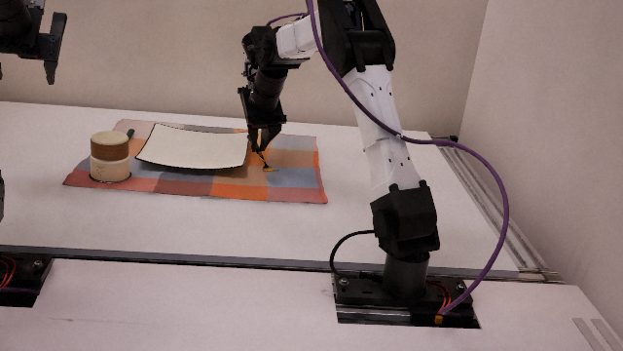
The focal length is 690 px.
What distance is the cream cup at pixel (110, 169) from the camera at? 129 cm
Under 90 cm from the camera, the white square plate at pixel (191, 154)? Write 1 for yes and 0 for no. 0
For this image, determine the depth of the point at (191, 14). 164 cm
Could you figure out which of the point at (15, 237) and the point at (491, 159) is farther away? The point at (491, 159)
